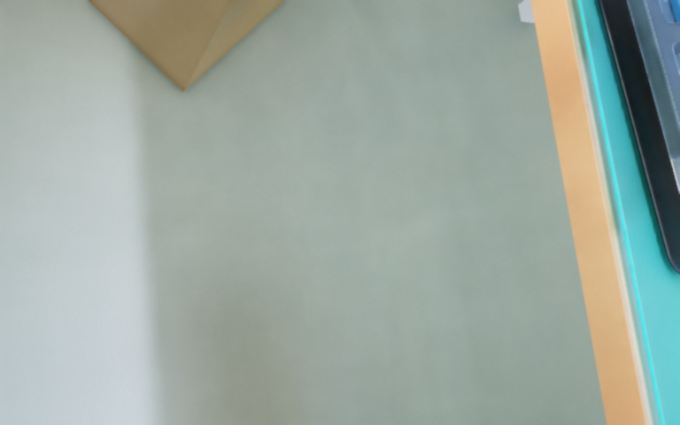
Is the point at [629, 99] at less than 10 centimetres from the camera? Reply YES or NO.
NO.
I'd like the distance from the camera to the point at [635, 14]. Write numbers in words.
Twenty-six centimetres.
Depth reading at the point at [679, 105]? Write numbers in words.
Twenty-five centimetres.
Find the distance between the point at [657, 82] and the camera. Write numbers in words.
Twenty-six centimetres.
How far away from the viewer does the point at [625, 64] sit? Write numbers in words.
Twenty-seven centimetres.
